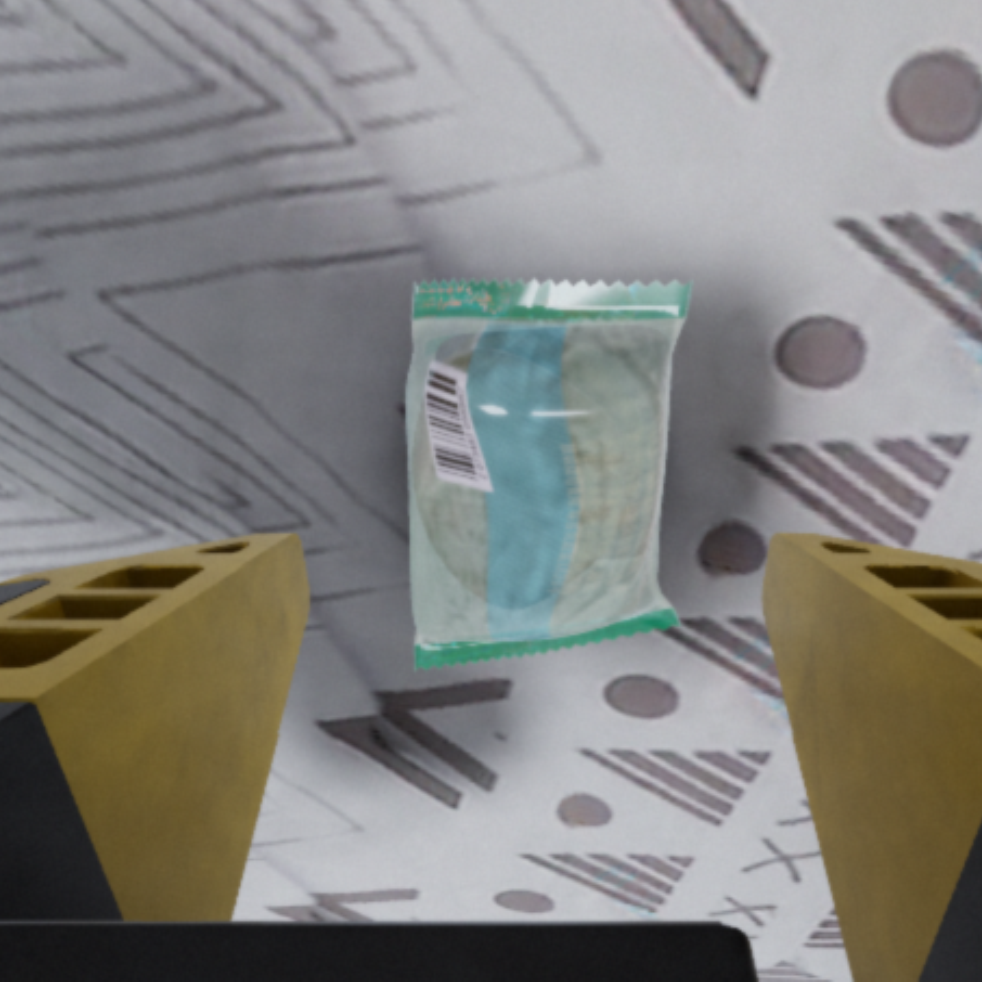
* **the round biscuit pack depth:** 13 cm
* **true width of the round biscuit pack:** 4 cm
